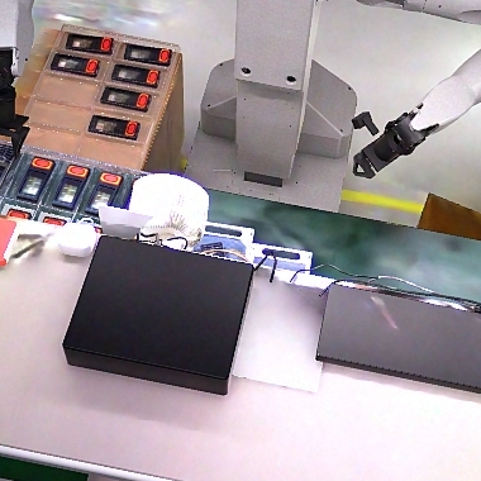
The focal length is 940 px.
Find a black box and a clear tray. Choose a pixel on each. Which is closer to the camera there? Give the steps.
Black box: at (158, 304), depth ≈ 156.4 cm
Clear tray: at (61, 119), depth ≈ 242.2 cm
Compare the depths: 156.4 < 242.2
Closer to the camera: black box
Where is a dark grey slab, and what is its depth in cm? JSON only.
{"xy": [442, 334], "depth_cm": 162.6}
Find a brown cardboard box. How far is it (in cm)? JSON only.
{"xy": [172, 117], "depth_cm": 261.6}
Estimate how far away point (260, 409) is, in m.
1.549
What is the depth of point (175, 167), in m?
2.880
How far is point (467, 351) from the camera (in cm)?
161.2
